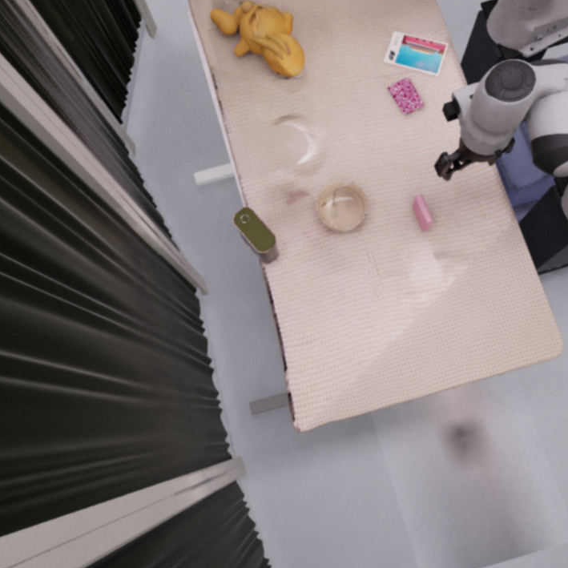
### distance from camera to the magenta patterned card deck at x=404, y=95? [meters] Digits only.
1.61

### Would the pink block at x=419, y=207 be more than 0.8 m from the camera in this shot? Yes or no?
Yes.

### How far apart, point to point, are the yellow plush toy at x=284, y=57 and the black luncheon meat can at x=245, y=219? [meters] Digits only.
0.43

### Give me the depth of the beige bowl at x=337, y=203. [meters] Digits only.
1.56

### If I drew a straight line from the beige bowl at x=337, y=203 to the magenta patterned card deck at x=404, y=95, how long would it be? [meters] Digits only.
0.33

